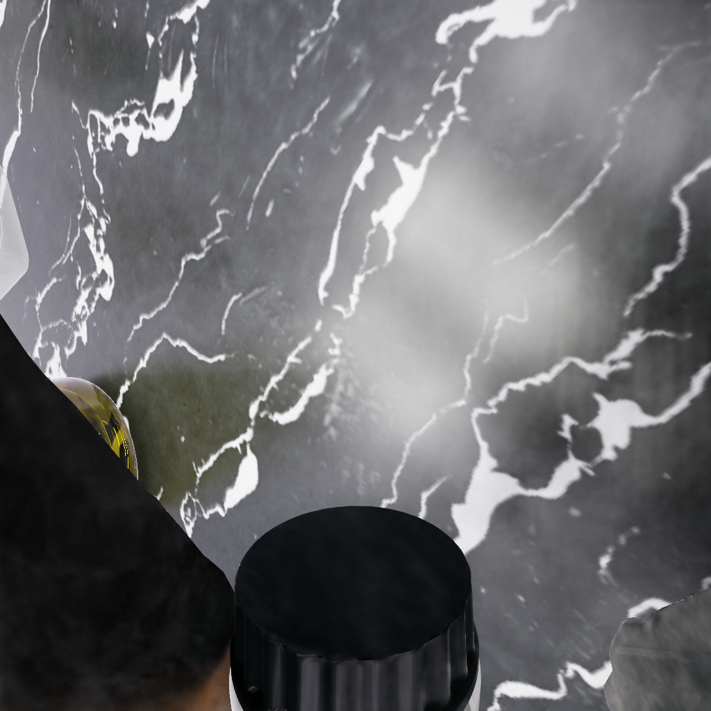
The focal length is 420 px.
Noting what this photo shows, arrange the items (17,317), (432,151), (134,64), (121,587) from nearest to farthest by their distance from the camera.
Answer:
(121,587)
(432,151)
(134,64)
(17,317)

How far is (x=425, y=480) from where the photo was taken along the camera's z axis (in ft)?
0.339

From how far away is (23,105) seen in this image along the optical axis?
189mm

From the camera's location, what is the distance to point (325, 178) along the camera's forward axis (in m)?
0.108

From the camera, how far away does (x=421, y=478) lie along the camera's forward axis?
0.104m

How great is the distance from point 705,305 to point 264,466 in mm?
117

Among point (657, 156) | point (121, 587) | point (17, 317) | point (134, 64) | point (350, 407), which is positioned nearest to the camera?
point (121, 587)

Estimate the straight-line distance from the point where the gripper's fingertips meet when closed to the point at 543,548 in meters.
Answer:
0.041

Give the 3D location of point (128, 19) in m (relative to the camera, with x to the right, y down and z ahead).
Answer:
(-0.078, -0.115, 0.142)

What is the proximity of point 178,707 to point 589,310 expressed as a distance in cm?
8.5

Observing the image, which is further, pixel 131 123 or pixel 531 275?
pixel 131 123

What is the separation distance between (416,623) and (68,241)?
0.208 m

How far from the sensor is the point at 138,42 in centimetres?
14.1

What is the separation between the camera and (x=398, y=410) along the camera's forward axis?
0.105 meters

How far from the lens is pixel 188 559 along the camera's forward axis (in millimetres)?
38

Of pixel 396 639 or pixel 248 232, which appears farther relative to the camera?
pixel 248 232

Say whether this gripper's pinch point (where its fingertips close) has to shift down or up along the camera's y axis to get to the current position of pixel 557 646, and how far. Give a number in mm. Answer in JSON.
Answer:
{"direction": "down", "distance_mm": 27}

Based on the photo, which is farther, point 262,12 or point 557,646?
point 262,12

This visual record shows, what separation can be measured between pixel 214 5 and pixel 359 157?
0.230 feet

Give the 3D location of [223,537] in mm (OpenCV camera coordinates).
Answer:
(-47, 65, 149)

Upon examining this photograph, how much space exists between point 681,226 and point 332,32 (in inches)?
3.51

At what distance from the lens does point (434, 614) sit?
0.042 metres

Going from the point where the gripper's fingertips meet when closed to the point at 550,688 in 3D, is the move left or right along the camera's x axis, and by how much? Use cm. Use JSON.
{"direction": "right", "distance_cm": 3.2}

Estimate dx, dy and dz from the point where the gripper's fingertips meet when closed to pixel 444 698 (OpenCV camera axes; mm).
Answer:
(-3, -4, -21)

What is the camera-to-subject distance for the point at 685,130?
7.0 cm

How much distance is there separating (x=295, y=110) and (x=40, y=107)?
0.479 feet

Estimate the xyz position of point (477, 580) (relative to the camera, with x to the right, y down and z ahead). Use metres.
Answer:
(0.029, 0.053, 0.099)
